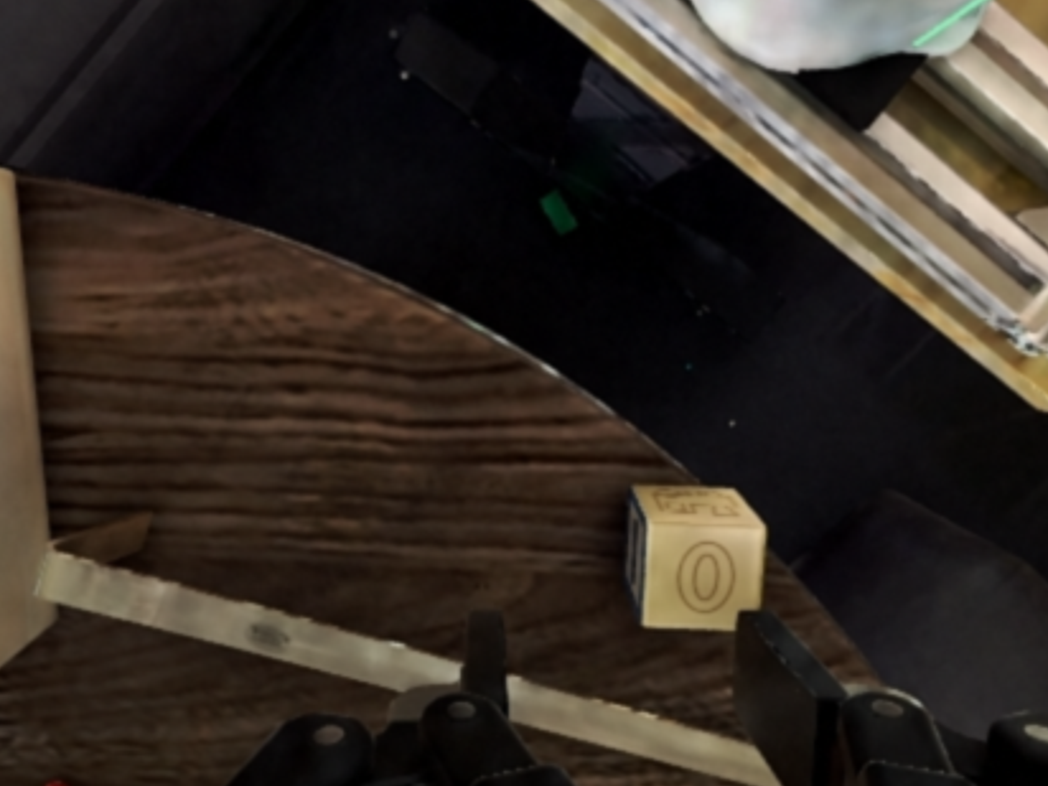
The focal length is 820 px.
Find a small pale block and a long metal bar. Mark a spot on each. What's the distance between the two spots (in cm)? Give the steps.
Small pale block: pixel (705, 555), depth ≈ 20.9 cm
Long metal bar: pixel (69, 558), depth ≈ 19.8 cm
Gap across the image ≈ 15.7 cm
Depth gap = 20.9 − 19.8 = 1.1 cm
Straight-line distance = √(gap across the image² + depth gap²) = √(15.7² + 1.1²) = 15.7 cm
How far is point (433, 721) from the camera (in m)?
0.115
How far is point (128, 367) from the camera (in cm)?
23.5
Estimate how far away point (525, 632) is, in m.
0.246
